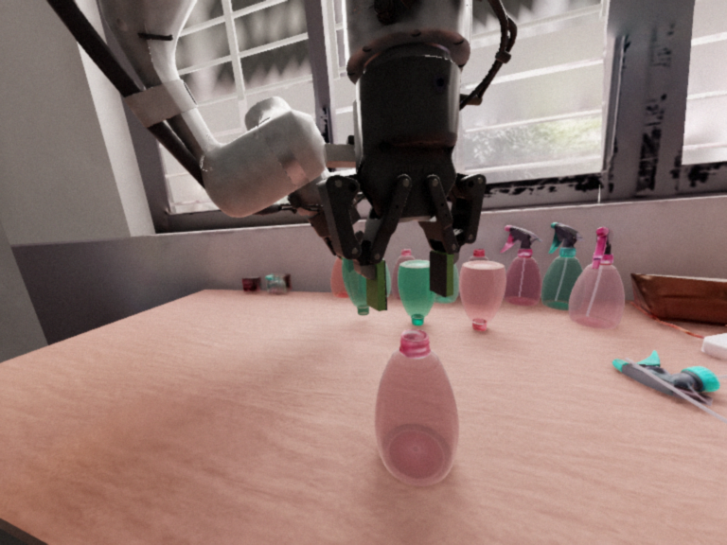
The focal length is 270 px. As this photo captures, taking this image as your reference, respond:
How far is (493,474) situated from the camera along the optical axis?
25.4 centimetres

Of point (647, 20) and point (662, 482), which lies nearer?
point (662, 482)

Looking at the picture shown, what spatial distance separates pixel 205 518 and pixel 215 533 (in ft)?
0.058

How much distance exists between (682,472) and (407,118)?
0.395 m

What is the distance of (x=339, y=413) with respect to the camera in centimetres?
33.9

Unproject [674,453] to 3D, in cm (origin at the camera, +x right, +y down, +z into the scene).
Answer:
(30.7, 17.9, 26.5)

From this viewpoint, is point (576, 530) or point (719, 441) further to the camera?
point (719, 441)

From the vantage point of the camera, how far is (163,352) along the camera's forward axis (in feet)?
1.697

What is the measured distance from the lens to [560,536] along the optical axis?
0.205 metres

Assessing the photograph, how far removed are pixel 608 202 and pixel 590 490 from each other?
71.0cm

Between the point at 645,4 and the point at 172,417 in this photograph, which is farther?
the point at 645,4

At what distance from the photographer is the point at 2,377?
463 millimetres

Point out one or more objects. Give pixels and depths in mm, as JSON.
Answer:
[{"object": "pink spray bottle", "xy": [521, 293], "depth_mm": 630}]

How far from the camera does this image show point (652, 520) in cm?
21.2

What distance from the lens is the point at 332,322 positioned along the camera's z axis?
61.3cm

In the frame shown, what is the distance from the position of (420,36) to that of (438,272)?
0.166 metres

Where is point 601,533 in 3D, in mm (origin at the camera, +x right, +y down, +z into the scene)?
(183, 200, 206)

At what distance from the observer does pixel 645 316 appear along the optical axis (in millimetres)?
558
